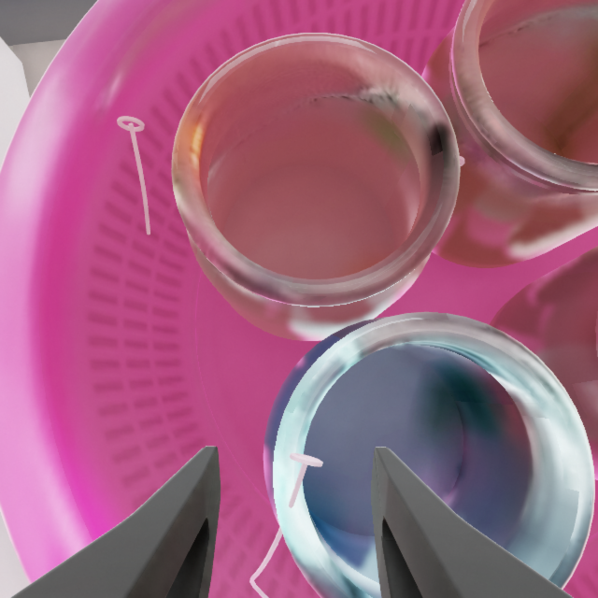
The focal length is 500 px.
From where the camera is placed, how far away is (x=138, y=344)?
186 mm

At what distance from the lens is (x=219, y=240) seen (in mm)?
129

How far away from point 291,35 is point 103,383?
0.391ft

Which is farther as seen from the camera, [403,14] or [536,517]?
[403,14]

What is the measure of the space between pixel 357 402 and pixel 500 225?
0.296ft

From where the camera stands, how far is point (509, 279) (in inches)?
8.93

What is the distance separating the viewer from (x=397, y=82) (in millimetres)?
138

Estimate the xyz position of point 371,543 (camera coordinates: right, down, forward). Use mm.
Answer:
(27, 92, 189)

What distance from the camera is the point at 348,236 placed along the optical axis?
0.222 m

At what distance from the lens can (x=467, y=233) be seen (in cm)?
18.3

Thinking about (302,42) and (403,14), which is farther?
(403,14)

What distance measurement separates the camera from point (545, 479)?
13.0 centimetres

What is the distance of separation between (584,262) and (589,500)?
0.242ft

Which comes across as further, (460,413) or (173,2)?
(460,413)

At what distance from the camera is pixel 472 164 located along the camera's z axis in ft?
0.505

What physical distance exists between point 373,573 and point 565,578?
0.060 m

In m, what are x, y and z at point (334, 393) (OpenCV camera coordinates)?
(0.015, 0.039, 0.209)
